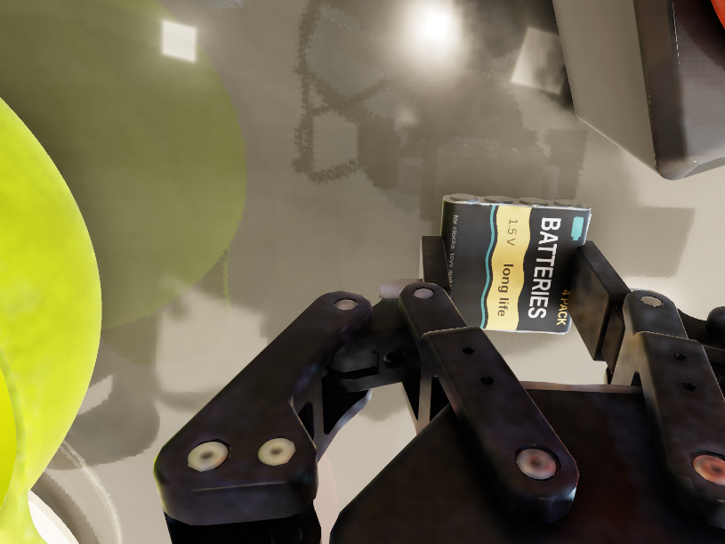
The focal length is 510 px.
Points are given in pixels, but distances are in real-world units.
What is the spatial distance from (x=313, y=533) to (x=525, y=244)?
103 millimetres

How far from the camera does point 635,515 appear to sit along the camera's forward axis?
6.8 centimetres

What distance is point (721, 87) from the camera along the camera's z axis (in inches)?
3.67

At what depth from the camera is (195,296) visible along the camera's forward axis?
21.9 cm

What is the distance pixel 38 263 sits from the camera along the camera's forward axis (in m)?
0.136

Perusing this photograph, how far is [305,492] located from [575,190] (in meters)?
0.149

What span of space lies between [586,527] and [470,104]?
0.458 ft

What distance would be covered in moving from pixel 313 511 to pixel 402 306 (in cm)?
4.7

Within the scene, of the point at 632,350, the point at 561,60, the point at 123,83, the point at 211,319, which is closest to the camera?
the point at 632,350

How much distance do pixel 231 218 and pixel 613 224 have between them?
0.474ft

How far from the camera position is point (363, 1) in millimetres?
162

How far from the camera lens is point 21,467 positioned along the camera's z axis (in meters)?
0.143

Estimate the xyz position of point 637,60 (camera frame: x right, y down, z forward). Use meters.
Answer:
(0.056, -0.043, 0.099)

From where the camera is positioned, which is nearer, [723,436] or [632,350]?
[723,436]

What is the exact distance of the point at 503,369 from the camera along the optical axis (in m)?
0.086

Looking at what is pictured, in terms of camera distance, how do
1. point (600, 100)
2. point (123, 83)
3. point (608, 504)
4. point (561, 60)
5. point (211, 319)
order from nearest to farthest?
point (608, 504) < point (600, 100) < point (561, 60) < point (123, 83) < point (211, 319)

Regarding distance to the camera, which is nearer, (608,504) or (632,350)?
(608,504)

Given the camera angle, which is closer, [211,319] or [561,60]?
[561,60]

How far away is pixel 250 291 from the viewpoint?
8.47 inches

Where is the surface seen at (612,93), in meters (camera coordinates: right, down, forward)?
(0.062, -0.044, 0.121)

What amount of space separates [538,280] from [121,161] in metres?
0.153

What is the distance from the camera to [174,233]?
207 millimetres

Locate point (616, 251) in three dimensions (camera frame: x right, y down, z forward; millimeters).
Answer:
(99, -8, 189)
